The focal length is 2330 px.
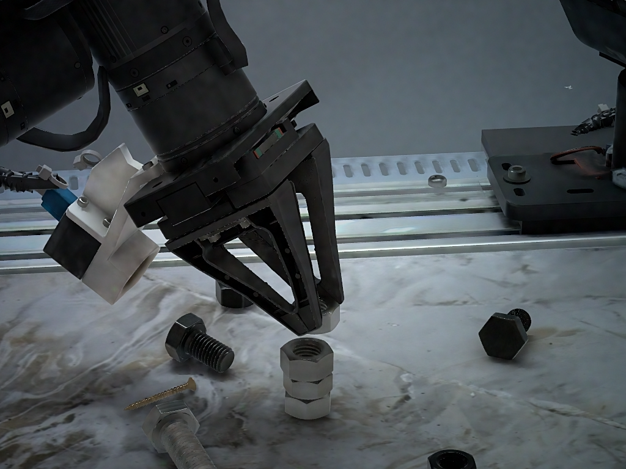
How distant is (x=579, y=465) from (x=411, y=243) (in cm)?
24.4

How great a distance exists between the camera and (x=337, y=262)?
3.711 feet

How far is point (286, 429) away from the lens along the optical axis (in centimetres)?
113.3

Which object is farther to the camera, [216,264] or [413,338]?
[413,338]

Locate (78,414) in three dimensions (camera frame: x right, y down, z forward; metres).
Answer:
(-0.115, 0.089, 1.145)

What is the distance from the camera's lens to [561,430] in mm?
1134

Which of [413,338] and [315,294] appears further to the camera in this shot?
[413,338]

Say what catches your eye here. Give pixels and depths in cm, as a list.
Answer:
- silver screw (180, 437): 109.3 cm
- silver nut (294, 362): 112.5 cm
- black screw (515, 323): 118.6 cm

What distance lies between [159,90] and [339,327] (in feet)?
0.682

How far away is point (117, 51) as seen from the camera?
3.526 ft

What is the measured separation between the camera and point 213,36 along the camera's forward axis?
1.086 m

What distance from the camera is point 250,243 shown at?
1141 mm

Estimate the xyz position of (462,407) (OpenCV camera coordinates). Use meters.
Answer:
(0.074, 0.086, 1.154)

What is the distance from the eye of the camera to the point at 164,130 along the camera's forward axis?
1.084 m

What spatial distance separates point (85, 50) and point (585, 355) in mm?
319

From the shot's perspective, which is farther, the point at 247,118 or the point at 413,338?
the point at 413,338

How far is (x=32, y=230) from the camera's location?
1.331 m

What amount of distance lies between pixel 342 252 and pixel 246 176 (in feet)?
0.804
